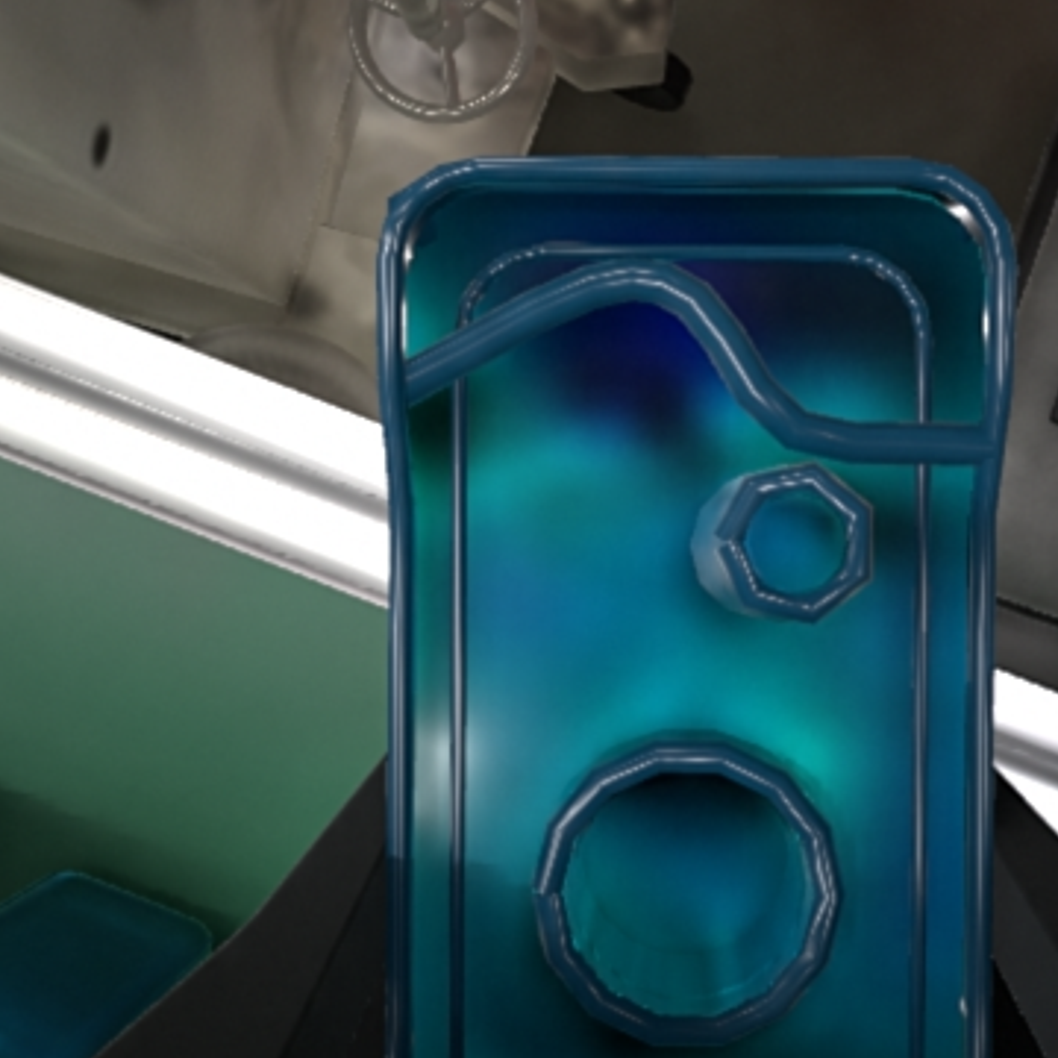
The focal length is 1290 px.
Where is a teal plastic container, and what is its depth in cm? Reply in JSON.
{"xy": [774, 671], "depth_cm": 10.6}
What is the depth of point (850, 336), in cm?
10.6
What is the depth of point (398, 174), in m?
1.028
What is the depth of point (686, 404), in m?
0.106
